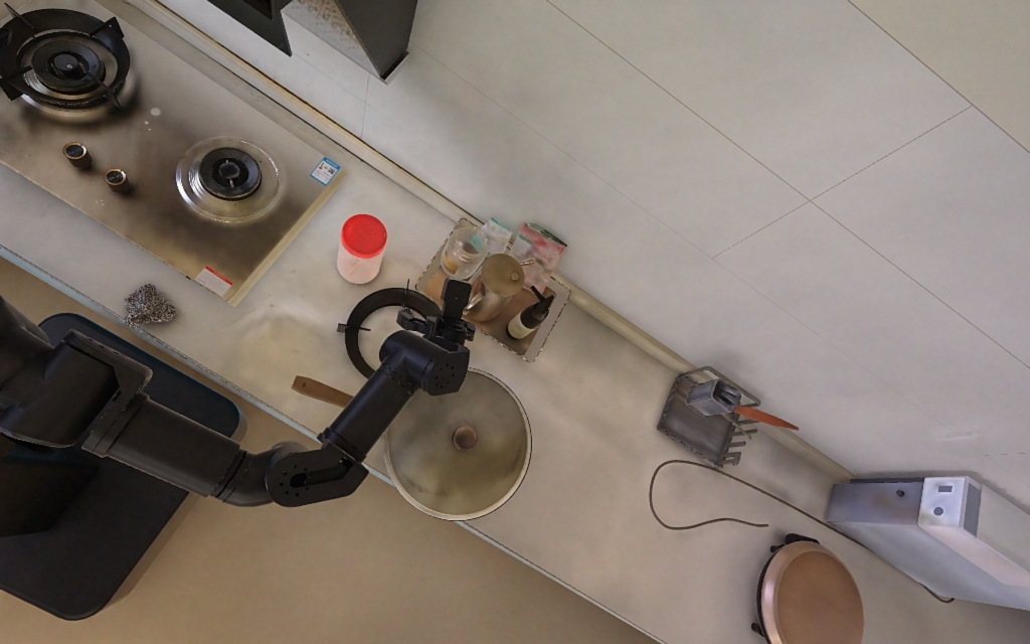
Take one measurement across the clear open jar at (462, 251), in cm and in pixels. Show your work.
Real size ≈ 9.7 cm
Opposite edges: (446, 243), (482, 261)
Apparent size = √((482 - 446)² + (261 - 243)²) = 40 px
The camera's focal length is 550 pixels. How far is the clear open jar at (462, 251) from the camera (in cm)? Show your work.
Distance = focal length × real size / apparent size = 550 × 9.7 / 40 = 133.4 cm
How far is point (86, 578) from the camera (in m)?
1.344
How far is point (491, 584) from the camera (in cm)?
195.4
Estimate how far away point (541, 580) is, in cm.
201.7
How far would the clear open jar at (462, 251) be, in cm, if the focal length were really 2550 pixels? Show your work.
Distance = focal length × real size / apparent size = 2550 × 9.7 / 40 = 618.4 cm
